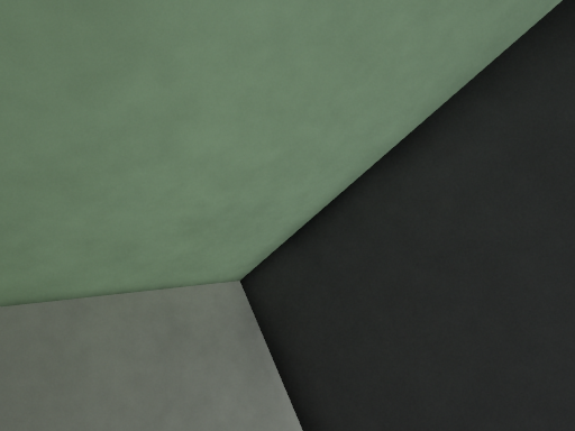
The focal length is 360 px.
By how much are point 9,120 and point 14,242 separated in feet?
0.97

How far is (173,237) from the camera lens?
87.8 cm

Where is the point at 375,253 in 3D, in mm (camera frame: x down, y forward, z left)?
(102, 987, -240)

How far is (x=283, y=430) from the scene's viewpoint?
1082 millimetres

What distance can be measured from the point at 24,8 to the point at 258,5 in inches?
10.32

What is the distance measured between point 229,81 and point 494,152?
0.61 meters

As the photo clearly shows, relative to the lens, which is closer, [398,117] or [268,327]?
[398,117]

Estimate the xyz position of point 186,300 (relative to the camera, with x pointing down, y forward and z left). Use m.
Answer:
(0.266, 1.139, 0.316)

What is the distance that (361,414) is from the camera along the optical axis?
99.7 centimetres

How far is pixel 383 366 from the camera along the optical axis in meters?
0.96

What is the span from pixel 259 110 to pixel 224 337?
0.78 meters

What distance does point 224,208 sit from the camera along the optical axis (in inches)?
33.97

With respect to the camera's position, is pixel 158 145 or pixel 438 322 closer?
pixel 158 145

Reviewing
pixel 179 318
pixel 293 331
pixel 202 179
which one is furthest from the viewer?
pixel 293 331

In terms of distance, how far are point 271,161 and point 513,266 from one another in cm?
56.8

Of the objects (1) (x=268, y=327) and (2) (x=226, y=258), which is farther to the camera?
(1) (x=268, y=327)

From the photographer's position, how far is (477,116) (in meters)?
0.83

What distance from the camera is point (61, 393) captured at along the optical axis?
79.1 centimetres

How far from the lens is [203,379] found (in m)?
1.02

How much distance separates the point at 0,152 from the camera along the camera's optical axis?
0.50 m

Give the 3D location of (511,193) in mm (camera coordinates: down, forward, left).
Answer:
(-47, 784, -485)

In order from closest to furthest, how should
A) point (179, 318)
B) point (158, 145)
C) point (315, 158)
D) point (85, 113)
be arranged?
1. point (85, 113)
2. point (158, 145)
3. point (315, 158)
4. point (179, 318)

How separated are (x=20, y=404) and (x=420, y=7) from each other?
1.06 m
